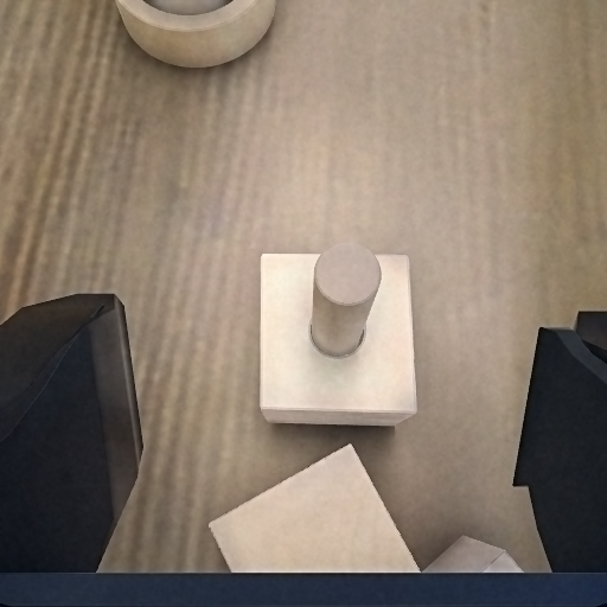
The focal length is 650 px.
Measured in 3D, the distance from the light wooden ring near <222, 46> to the wooden stick near <347, 266> is 0.097 metres.
The z-distance from the camera to point <153, 478> is 0.141 metres.
By my estimate, the light wooden ring near <222, 46> is 0.161 metres from the camera.
The depth of the wooden stick near <347, 266> is 0.088 metres.
From the viewpoint of this photo, point <177, 125> is 0.164 metres away.
Measured from the camera, the closer of point <536, 106> and point <304, 594> is point <304, 594>.
The distance between the lens and point <491, 357> is 0.149 metres.
